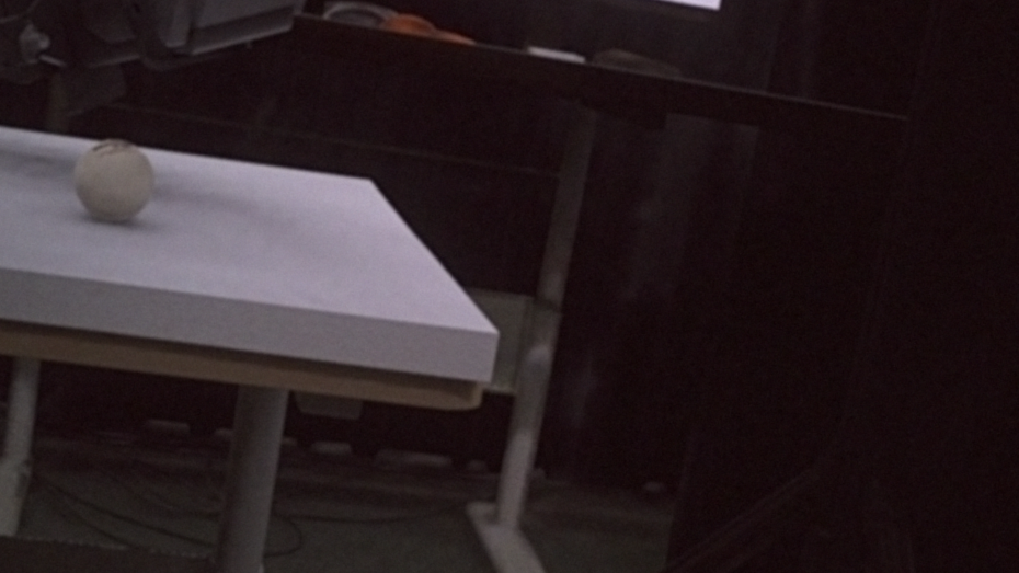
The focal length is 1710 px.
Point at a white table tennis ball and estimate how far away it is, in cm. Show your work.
Pixel: (129, 184)
Edges: (73, 180), (154, 180)
Size in the image = 154 − 73 = 81 px
Actual size ≈ 3.9 cm
Distance from the camera = focal length × actual size ÷ size in the image = 1710 × 3.9 ÷ 81 = 82.3 cm
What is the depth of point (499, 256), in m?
2.965
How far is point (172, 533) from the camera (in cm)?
241.0
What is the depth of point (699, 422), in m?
2.416
